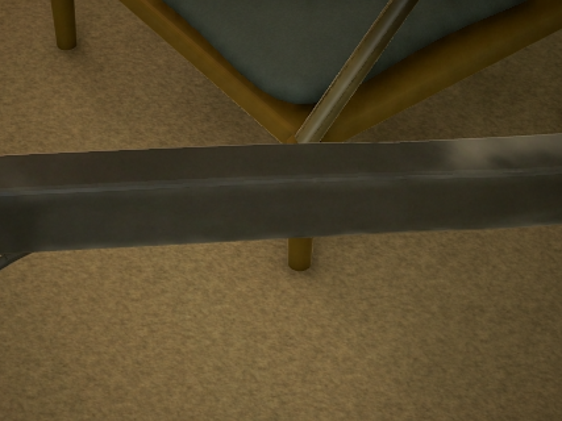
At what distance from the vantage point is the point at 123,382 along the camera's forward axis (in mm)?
1696

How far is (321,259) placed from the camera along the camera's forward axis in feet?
6.032

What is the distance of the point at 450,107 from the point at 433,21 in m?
0.267

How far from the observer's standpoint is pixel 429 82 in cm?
179.0

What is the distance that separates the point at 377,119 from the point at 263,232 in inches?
50.74

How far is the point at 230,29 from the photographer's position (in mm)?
1784

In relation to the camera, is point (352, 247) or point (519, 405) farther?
point (352, 247)

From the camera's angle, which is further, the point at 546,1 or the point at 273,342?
the point at 546,1

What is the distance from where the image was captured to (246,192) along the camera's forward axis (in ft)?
1.554

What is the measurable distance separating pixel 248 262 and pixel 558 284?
14.24 inches

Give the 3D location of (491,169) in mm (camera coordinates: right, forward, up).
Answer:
(66, 487, 13)

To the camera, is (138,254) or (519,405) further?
(138,254)

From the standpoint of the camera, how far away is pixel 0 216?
0.463 m

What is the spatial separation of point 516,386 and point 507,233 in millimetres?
240

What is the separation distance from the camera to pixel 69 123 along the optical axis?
2.013 metres

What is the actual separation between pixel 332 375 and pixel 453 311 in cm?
17.1

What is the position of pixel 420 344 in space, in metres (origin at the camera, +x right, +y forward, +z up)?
(0.155, 1.744, -0.149)

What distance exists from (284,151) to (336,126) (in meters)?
1.250

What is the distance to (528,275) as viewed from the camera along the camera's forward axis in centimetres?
182.6

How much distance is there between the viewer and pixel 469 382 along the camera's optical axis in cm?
170.4

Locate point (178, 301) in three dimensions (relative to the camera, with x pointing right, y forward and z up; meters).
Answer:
(-0.117, 1.785, -0.104)
